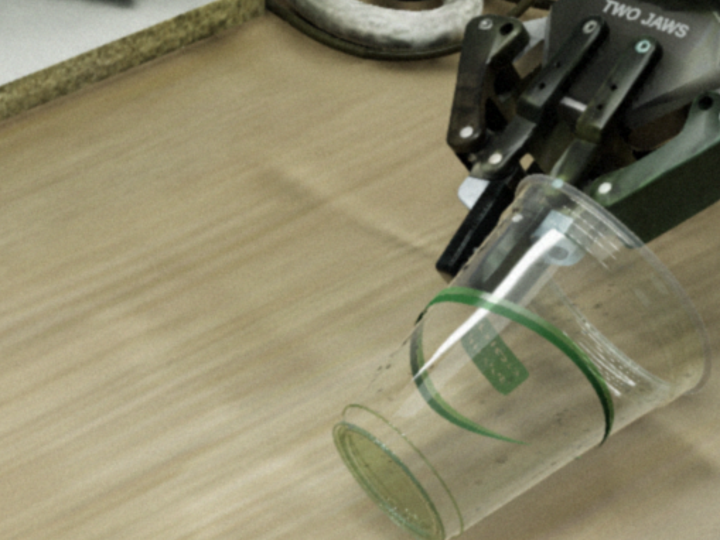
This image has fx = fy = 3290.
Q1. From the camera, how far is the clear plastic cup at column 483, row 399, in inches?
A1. 41.5 inches

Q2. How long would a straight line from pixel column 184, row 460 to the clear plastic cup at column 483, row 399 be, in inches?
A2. 4.9 inches

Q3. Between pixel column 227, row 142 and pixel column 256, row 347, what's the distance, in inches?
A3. 5.7 inches

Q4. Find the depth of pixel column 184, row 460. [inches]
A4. 44.2 inches

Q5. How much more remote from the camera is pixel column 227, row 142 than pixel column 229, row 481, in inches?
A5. 7.5 inches

